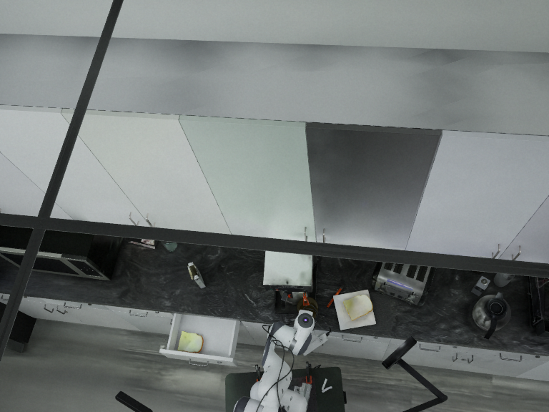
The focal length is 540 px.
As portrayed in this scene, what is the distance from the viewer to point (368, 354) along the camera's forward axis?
10.707ft

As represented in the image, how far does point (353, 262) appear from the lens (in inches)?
113.81

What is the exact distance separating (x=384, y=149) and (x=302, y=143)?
0.832ft

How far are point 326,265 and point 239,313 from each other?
1.741 feet

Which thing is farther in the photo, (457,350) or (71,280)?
(71,280)

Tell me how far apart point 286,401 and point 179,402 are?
144.1 centimetres

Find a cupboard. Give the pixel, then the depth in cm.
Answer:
[352,183], 190.0 cm

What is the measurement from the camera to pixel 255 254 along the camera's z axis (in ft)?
9.73

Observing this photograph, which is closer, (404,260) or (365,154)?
(404,260)

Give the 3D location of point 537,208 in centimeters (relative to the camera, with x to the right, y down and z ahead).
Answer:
(91.8, 0.9, 187.9)

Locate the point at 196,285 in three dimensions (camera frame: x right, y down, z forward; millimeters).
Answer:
(-421, 429, 2929)

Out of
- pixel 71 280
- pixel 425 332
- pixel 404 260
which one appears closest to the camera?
pixel 404 260

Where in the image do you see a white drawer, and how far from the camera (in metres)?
[217,330], 2.992 metres

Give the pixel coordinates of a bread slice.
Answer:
(352, 306)

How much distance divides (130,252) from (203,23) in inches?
65.95

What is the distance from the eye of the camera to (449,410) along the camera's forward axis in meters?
3.32

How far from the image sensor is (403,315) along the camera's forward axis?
2.74m

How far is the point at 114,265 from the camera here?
3.00 metres

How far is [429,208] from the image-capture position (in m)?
2.00

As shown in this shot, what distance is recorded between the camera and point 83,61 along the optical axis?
1.82m
